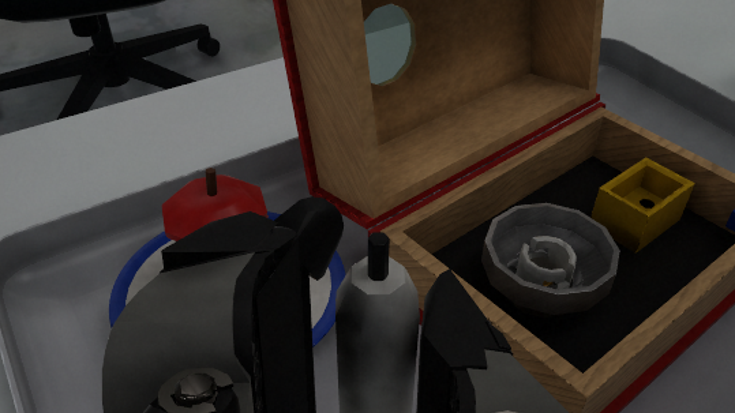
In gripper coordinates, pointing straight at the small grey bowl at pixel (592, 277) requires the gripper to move down.
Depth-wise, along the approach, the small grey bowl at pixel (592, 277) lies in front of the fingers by 5.1 in.
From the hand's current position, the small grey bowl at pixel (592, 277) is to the right.
